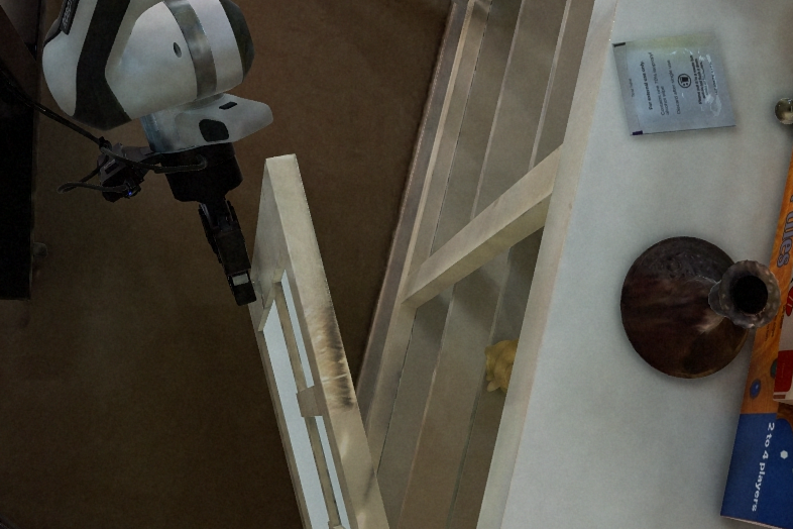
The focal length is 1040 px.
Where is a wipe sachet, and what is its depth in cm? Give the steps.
Location: (681, 65)
Edge pixels: (668, 36), (679, 131)
Size in pixels = sqrt((679 - 668)**2 + (131 - 36)**2) = 96 px
Actual size ~ 6.6 cm
Distance from the camera = focal length * actual size / size in pixels = 1040 * 6.6 / 96 = 71.5 cm
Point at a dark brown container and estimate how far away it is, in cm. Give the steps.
Location: (710, 292)
Edge pixels: (643, 251), (741, 349)
Size in pixels = sqrt((741 - 643)**2 + (349 - 251)**2) = 139 px
Actual size ~ 9.4 cm
Distance from the camera = focal length * actual size / size in pixels = 1040 * 9.4 / 139 = 70.3 cm
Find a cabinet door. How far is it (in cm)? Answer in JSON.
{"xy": [333, 472], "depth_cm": 92.6}
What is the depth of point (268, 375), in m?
1.49
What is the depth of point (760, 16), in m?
0.73
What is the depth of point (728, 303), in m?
0.61
